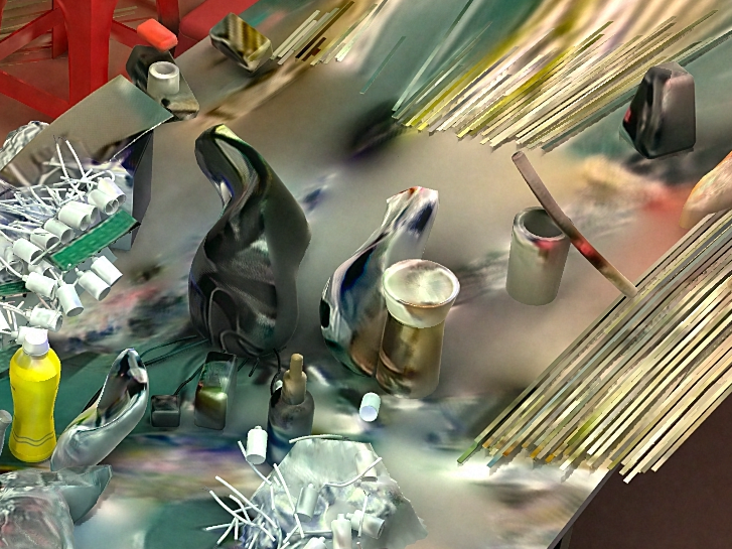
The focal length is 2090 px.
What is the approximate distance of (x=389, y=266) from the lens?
3.090 metres

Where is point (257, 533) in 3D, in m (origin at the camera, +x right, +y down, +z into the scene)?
(-0.145, 0.345, 2.785)

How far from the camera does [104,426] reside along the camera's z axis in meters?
2.789

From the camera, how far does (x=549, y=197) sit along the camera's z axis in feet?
10.384

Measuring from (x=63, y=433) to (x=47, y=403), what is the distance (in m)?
0.048

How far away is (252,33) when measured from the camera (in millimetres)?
3665

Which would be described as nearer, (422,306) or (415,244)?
(422,306)

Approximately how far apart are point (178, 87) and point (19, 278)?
610mm

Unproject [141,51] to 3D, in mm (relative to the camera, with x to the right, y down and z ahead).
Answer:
(-387, -384, 3614)

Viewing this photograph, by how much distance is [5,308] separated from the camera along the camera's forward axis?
303.0cm

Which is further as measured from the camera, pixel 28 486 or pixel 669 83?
pixel 669 83

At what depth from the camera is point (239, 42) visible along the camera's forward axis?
11.999 feet

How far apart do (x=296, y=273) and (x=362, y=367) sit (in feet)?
0.736

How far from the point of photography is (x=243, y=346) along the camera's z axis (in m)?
3.082

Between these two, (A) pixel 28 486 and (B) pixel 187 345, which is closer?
(A) pixel 28 486

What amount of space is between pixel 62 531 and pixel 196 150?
2.541 feet

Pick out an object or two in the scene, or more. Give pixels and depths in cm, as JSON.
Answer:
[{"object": "yellow drink bottle", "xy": [35, 440], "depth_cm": 285.7}, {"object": "black bag", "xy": [255, 292], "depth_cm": 309.6}]

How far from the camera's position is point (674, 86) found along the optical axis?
11.629 ft
